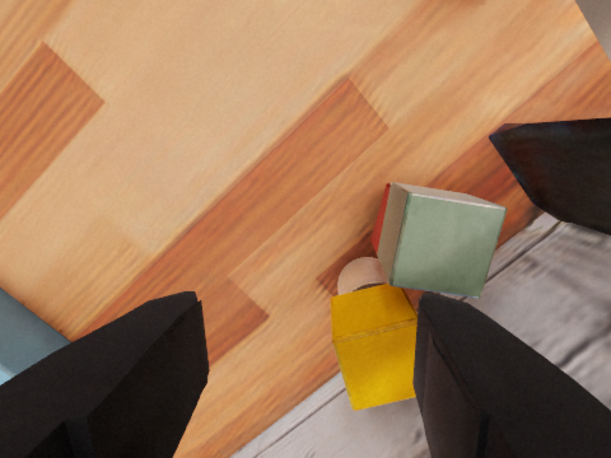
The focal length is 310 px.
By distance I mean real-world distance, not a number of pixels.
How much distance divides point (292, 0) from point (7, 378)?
0.200m

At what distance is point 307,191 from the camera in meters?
0.146

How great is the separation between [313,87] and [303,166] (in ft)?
0.110

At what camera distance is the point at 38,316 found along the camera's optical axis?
174 mm

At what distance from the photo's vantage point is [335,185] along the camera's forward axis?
0.144 metres

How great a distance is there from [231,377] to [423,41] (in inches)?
7.45

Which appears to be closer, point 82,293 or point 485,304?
point 485,304

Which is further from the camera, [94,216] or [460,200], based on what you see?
[94,216]

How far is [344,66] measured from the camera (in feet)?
0.431

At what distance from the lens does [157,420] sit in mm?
58

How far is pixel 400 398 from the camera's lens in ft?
0.334

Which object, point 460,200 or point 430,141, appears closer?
point 460,200

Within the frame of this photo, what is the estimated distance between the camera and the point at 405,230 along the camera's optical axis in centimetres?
8.8

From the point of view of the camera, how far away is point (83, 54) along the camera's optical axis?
0.457 ft

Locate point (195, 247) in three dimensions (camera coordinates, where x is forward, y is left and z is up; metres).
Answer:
(0.158, 0.052, -0.009)

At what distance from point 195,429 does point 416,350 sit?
170mm

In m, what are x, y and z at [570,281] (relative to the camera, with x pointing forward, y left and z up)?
(0.102, -0.095, -0.019)
